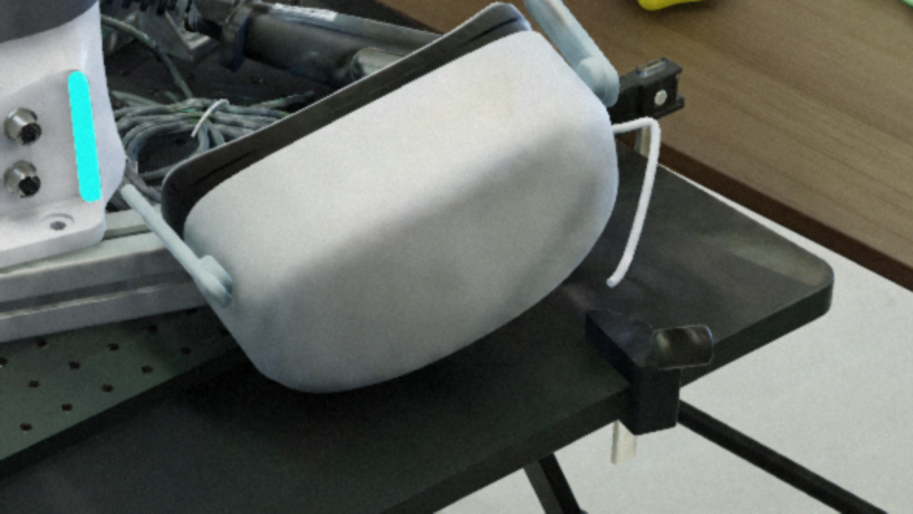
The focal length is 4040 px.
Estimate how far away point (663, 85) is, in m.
2.199
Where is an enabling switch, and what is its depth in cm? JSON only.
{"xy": [246, 34], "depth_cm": 218.1}
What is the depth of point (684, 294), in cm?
208.7
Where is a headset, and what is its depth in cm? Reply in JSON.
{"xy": [421, 222], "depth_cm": 191.0}
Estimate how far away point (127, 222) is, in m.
2.018
